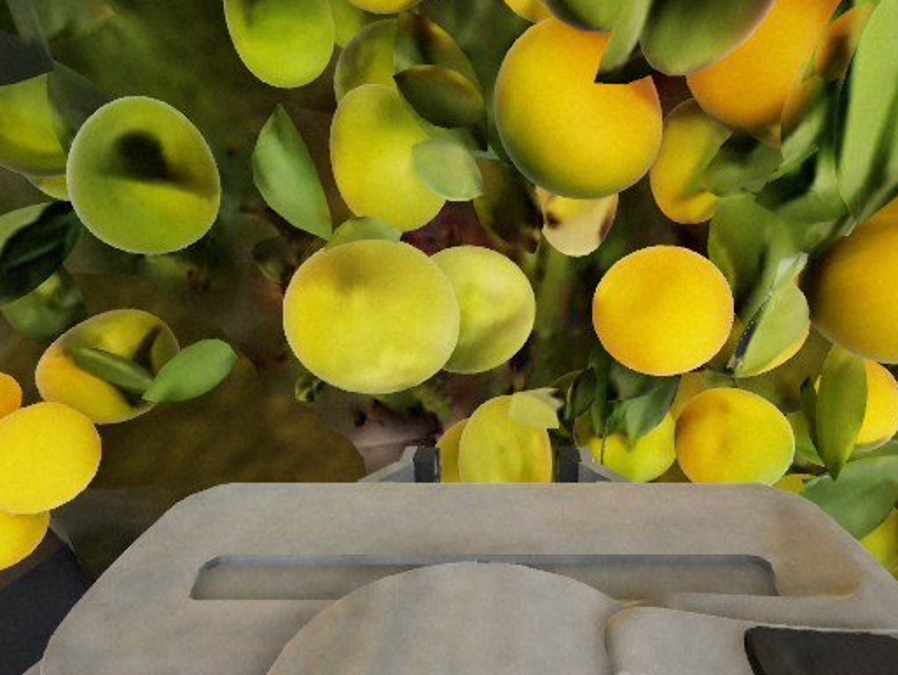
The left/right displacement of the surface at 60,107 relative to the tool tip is 21 cm left.
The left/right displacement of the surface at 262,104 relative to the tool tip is 16 cm left.
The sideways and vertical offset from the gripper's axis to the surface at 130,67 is 25 cm left and 21 cm up.
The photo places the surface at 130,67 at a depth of 32 cm.
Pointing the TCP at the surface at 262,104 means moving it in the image up.
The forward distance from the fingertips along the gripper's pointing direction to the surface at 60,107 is 5 cm.
